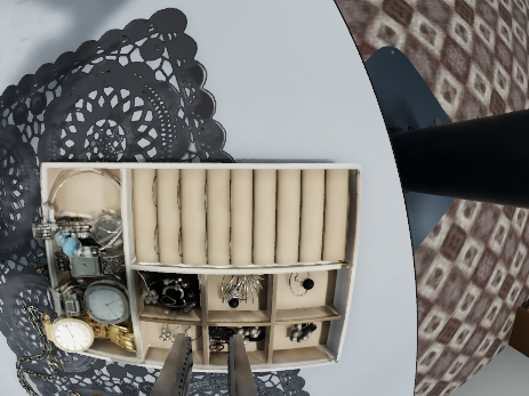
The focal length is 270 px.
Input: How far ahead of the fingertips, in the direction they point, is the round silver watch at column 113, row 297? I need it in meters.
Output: ~0.046 m
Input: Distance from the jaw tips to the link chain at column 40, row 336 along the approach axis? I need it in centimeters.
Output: ~6.0 cm
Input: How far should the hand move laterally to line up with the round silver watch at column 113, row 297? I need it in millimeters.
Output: left by 73 mm
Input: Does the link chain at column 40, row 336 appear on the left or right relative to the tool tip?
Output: left
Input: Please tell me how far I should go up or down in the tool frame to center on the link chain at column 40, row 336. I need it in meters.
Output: down by 0.064 m
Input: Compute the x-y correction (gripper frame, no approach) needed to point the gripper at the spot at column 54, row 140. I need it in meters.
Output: left by 0.129 m; up by 0.123 m
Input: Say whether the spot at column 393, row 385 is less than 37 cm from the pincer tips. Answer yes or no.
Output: yes
